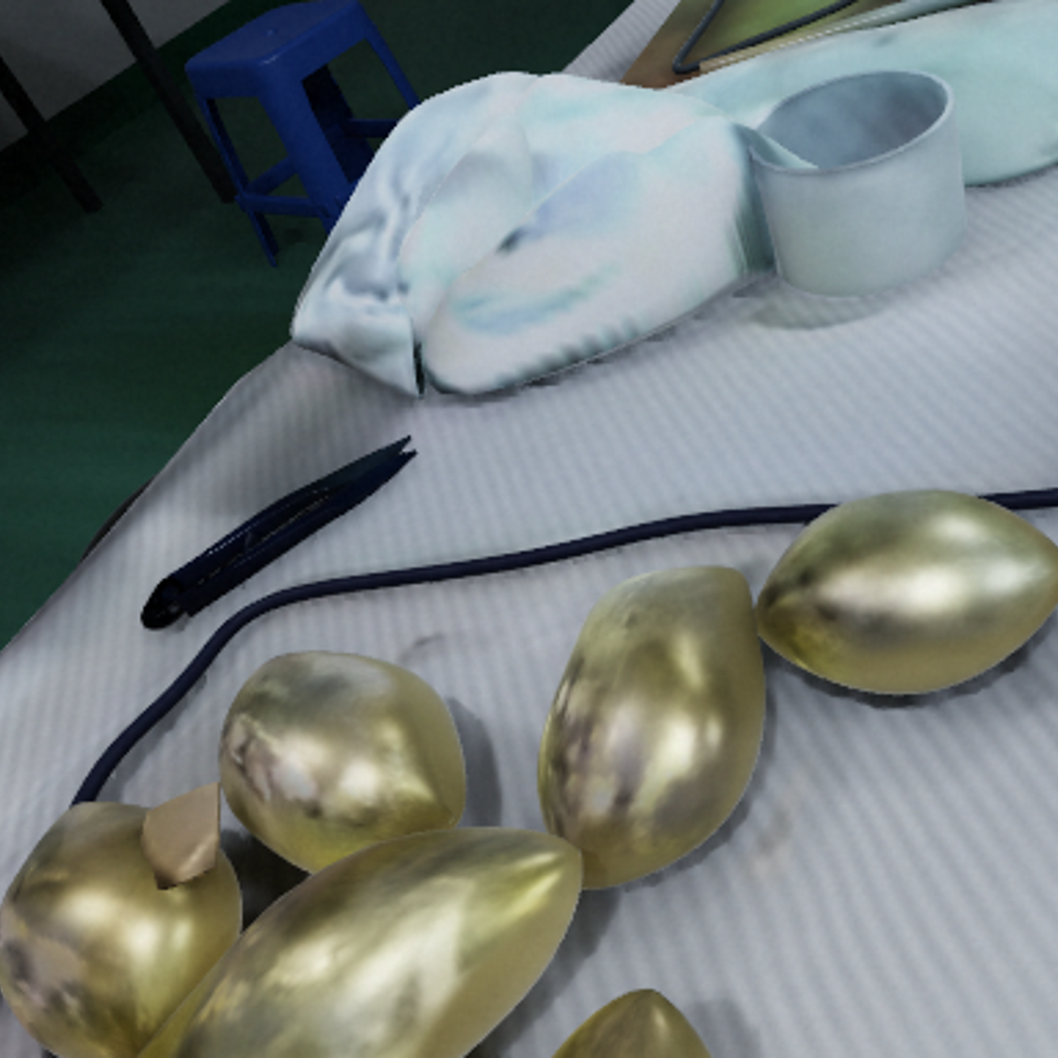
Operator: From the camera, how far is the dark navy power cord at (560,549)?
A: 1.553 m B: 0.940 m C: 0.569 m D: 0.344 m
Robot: D: 0.344 m
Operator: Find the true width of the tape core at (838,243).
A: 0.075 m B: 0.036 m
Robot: A: 0.075 m
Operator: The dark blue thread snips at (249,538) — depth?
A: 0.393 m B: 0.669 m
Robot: A: 0.393 m
